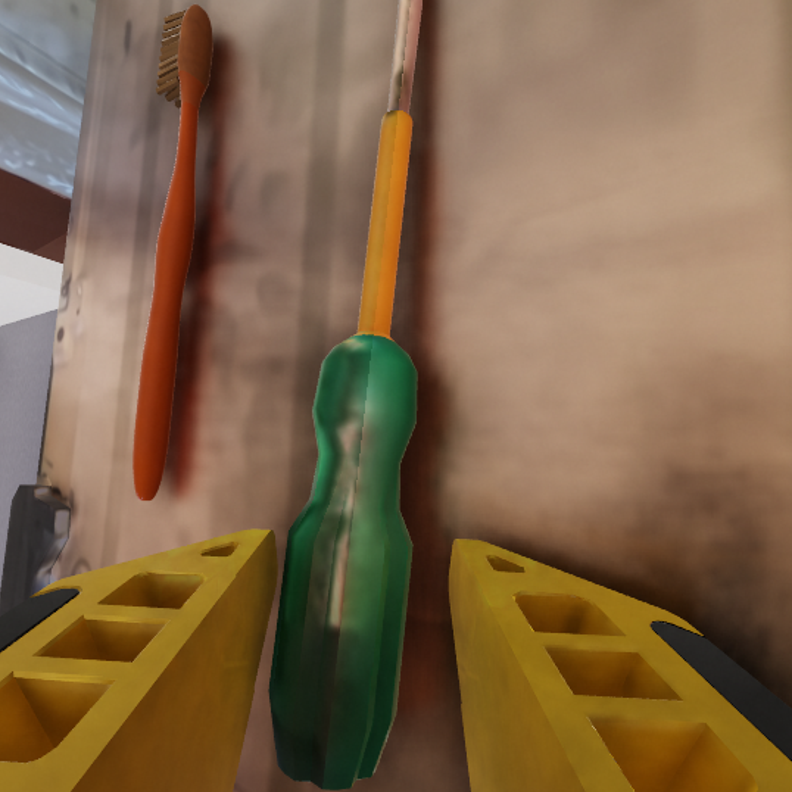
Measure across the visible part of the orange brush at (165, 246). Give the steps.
Real size ≈ 17.5 cm
Endpoints: (140, 500), (190, 6)
Size in pixels = √((190 - 140)² + (500 - 6)²) = 497 px
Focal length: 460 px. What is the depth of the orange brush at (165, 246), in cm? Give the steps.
Depth = focal length · real size / size in pixels = 460 · 17.5 / 497 = 16.2 cm
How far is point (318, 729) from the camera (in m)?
0.081
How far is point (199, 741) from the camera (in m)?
0.060
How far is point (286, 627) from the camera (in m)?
0.086
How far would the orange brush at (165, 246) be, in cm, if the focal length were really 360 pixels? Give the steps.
Depth = focal length · real size / size in pixels = 360 · 17.5 / 497 = 12.7 cm
